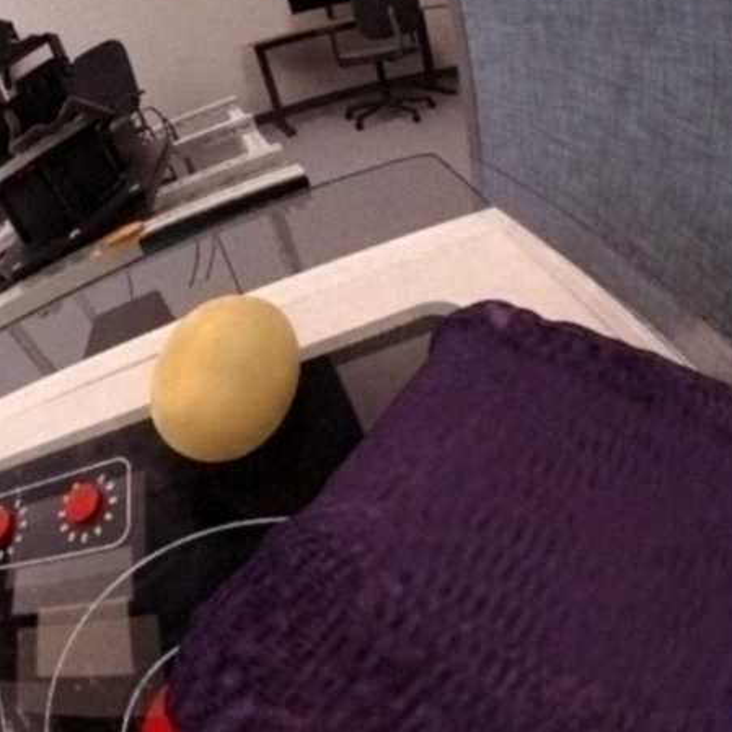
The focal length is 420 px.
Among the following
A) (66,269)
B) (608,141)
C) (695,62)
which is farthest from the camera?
(66,269)

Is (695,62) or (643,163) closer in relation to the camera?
(695,62)

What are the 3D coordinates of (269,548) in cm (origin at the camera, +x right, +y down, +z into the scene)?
(-1.5, 3.0, 6.3)

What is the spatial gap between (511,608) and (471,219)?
0.15m

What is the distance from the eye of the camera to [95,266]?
0.732 ft

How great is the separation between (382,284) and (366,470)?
8.9 cm

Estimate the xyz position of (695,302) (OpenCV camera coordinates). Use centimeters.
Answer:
(16.0, -2.7, 16.0)

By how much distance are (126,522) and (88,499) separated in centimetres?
1.4

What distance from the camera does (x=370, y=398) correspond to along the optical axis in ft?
0.35

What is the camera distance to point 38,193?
0.20 meters

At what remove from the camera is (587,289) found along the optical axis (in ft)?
0.41

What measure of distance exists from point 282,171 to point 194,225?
0.214 ft

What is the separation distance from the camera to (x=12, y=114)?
174mm

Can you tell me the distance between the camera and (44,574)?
8.0cm

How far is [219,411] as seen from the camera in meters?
0.08

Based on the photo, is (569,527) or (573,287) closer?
(569,527)

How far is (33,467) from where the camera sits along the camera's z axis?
4.20 inches
